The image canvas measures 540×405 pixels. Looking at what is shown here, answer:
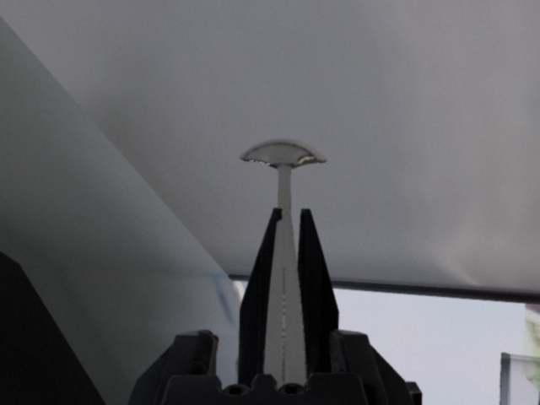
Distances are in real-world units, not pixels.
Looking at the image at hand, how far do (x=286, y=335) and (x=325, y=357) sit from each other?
57mm

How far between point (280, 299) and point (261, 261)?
0.034m

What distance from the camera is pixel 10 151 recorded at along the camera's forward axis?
197.9 centimetres

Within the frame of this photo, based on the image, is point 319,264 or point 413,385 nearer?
point 319,264

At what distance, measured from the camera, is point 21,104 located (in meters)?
1.718

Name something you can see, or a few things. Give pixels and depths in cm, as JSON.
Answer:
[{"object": "silver spoon", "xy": [282, 289], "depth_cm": 21.0}]

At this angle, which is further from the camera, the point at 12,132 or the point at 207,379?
the point at 12,132

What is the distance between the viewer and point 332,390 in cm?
11.0

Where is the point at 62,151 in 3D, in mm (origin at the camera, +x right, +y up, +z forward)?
(-641, 157, 1911)

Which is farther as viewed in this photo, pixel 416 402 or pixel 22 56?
pixel 22 56

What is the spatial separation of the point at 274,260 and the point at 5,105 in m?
1.717

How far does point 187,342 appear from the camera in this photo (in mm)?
158

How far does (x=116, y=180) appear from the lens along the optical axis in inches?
79.33

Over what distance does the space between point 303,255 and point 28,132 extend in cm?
178.6

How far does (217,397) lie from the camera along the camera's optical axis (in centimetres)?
10.8

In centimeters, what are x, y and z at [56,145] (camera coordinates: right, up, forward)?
(-65.1, 17.3, 188.6)

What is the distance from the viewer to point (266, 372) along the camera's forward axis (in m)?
0.179

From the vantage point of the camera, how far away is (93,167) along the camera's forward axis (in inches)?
77.32
